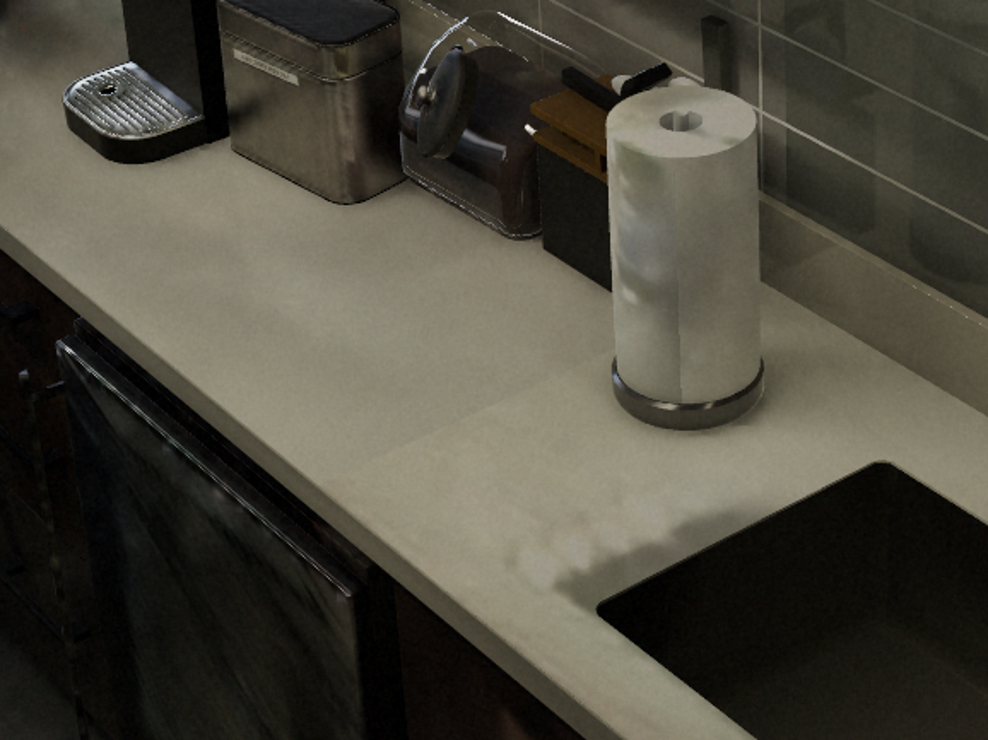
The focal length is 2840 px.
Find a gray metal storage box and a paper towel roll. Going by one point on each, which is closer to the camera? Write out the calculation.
Gray metal storage box: pixel (347, 70), depth: about 331.8 cm
Paper towel roll: pixel (694, 260), depth: about 283.9 cm
Compare the depths: 283.9 < 331.8
Closer: paper towel roll
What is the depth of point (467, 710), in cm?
282.4
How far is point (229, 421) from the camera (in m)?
3.035
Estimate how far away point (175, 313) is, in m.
3.216
